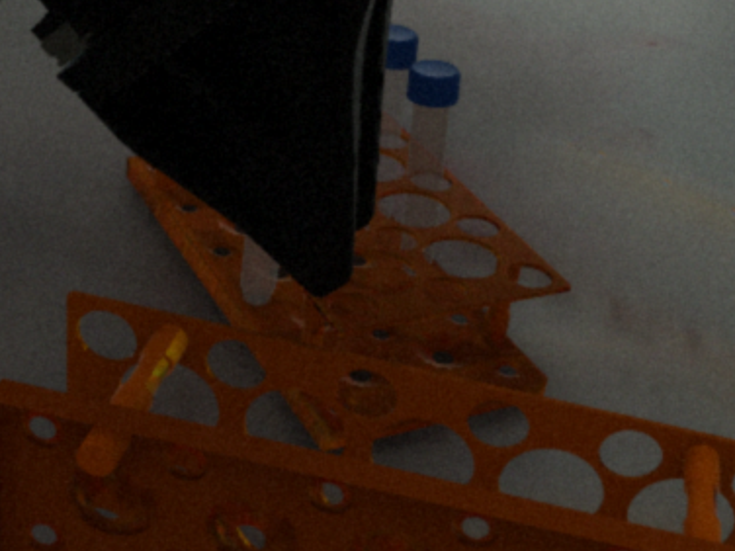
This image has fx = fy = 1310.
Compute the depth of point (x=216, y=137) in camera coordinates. About 12.5 inches.
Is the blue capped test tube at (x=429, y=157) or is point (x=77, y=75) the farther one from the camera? The blue capped test tube at (x=429, y=157) lies farther out.
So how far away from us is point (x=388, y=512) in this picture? About 13.1 inches.
